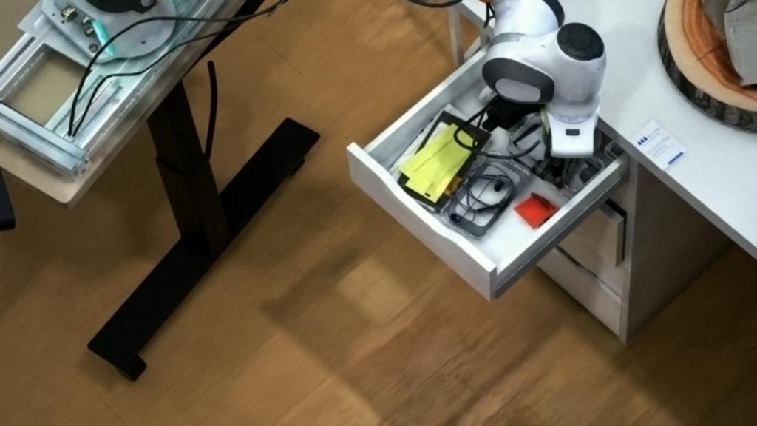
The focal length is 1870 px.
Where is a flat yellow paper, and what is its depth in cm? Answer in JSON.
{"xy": [443, 153], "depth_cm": 306.2}
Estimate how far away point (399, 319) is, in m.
3.618
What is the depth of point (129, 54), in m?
2.981
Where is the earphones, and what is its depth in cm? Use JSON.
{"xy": [499, 186], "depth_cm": 303.3}
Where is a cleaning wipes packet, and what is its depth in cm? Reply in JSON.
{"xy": [654, 144], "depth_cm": 289.7}
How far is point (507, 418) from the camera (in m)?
3.500
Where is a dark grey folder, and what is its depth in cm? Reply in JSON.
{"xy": [441, 120], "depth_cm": 309.9}
